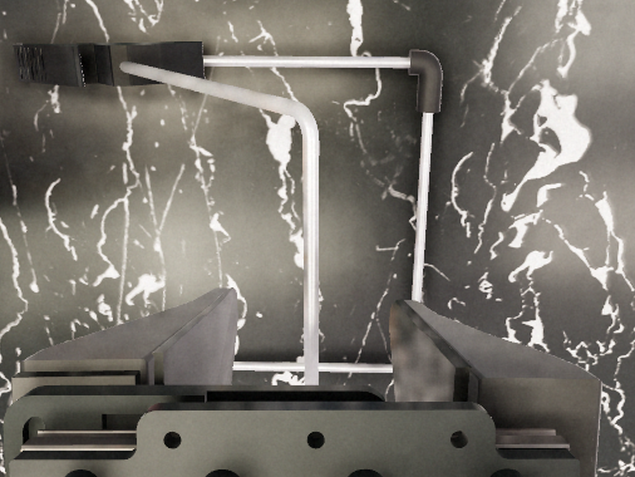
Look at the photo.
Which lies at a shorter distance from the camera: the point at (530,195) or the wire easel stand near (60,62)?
wire easel stand near (60,62)
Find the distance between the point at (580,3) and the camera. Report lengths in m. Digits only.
0.253
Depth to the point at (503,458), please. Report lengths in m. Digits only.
0.085
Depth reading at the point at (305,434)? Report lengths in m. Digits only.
0.085
